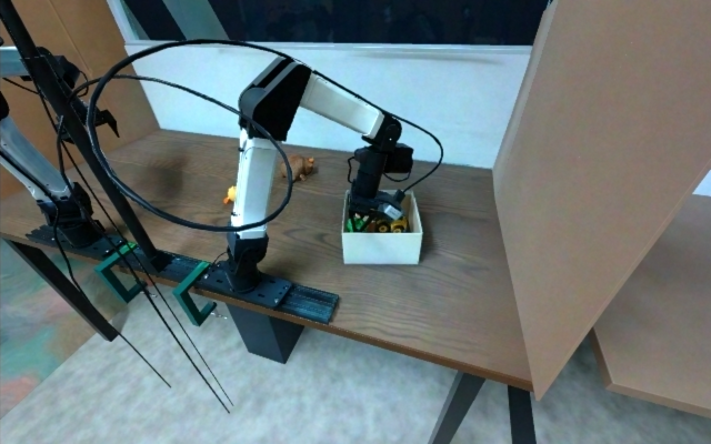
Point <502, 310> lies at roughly 0.616 m from the camera.
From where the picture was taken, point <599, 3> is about 0.454 m away.
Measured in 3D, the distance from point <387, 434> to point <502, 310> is 0.768 m.
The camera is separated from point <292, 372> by 1.250 m.
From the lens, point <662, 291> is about 0.647 m away.
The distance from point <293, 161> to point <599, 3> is 0.827 m.
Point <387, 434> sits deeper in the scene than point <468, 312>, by 0.456 m.
